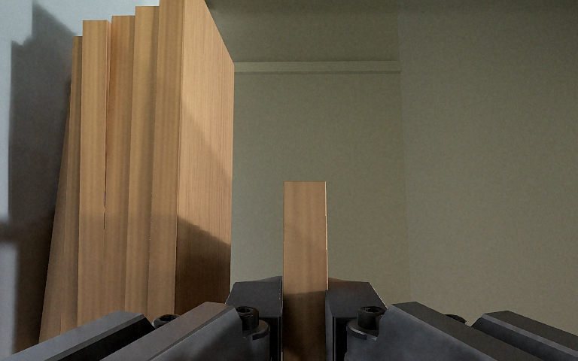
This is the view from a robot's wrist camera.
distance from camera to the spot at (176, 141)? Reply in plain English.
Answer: The camera's distance to the spot at (176, 141) comes out to 0.172 meters.
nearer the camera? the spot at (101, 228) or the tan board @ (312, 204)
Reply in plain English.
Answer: Of the tan board @ (312, 204) and the spot at (101, 228), the one nearer the lens is the tan board @ (312, 204).
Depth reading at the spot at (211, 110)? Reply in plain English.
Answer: The spot at (211, 110) sits 0.231 meters from the camera.
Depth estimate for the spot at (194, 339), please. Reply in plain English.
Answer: The spot at (194, 339) has a depth from the camera of 0.053 meters.
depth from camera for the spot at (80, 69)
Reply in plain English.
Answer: The distance from the camera to the spot at (80, 69) is 0.191 meters.
